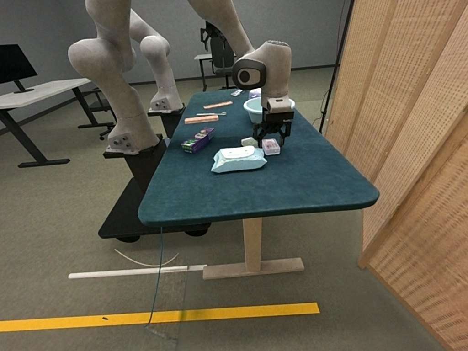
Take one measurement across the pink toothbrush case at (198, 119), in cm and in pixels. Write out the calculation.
Physical size ~ 19.0 cm
Opposite edges: (184, 121), (218, 117)
Apparent size = sqrt((218 - 184)**2 + (121 - 117)**2) = 34 px
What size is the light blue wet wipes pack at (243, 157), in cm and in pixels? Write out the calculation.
Physical size ~ 17.5 cm
Opposite edges: (215, 161), (263, 155)
Apparent size = sqrt((263 - 215)**2 + (161 - 155)**2) = 48 px
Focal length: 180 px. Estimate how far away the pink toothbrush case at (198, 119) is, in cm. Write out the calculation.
Distance from the camera = focal length * physical size / apparent size = 180 * 19.0 / 34 = 100.6 cm
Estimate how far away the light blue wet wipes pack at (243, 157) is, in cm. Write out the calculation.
Distance from the camera = focal length * physical size / apparent size = 180 * 17.5 / 48 = 65.6 cm
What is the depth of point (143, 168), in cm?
84.2
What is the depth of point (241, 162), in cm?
61.9
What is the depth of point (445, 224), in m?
0.633
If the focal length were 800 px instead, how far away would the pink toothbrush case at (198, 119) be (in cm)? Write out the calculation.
Distance from the camera = focal length * physical size / apparent size = 800 * 19.0 / 34 = 447.1 cm
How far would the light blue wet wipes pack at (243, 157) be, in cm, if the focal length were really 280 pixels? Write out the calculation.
Distance from the camera = focal length * physical size / apparent size = 280 * 17.5 / 48 = 102.1 cm
